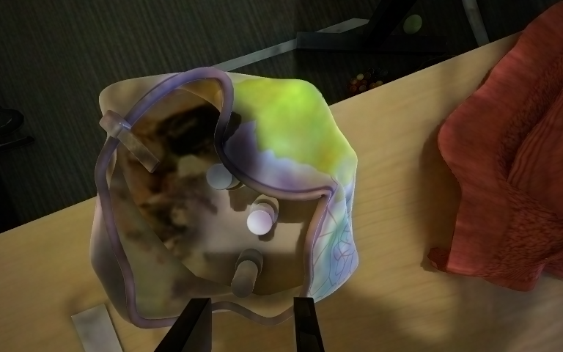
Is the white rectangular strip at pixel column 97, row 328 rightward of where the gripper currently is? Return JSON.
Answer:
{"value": false}
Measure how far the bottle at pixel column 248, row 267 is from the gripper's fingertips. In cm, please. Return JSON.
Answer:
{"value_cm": 6.7}
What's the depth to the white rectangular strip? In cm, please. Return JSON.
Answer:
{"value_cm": 22.3}
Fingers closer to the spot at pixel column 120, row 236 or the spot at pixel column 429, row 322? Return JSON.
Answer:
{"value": "spot at pixel column 120, row 236"}
